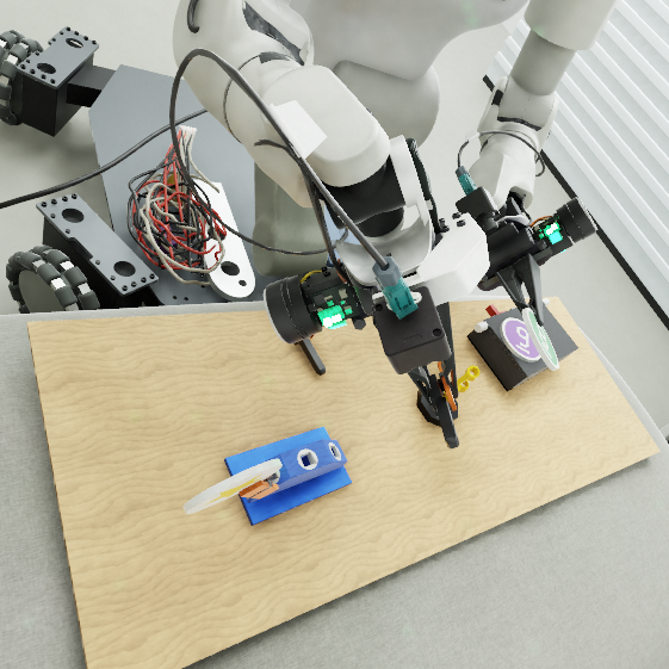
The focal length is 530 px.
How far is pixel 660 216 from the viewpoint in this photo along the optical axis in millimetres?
1780

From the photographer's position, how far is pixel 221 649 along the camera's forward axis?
0.345 metres

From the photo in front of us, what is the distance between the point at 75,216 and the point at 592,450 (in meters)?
0.763

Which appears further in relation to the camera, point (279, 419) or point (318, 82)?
point (279, 419)

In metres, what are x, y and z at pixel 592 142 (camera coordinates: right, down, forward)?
(0.974, -0.722, 1.956)

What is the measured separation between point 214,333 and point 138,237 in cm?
37.2

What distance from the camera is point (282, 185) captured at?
0.333 meters

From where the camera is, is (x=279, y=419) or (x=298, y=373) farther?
(x=298, y=373)

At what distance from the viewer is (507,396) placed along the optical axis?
2.028 ft

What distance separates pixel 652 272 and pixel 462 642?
5.848 ft

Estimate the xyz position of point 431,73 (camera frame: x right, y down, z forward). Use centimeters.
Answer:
(11.7, -31.1, 63.5)

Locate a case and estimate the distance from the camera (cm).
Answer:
[499, 360], 62.0 cm

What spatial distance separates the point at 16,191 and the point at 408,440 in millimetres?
816

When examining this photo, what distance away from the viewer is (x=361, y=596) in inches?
16.31

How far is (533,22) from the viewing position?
0.584 metres

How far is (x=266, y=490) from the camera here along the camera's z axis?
36.4 centimetres

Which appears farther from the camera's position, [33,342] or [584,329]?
[584,329]

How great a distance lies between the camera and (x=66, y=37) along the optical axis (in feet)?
3.221
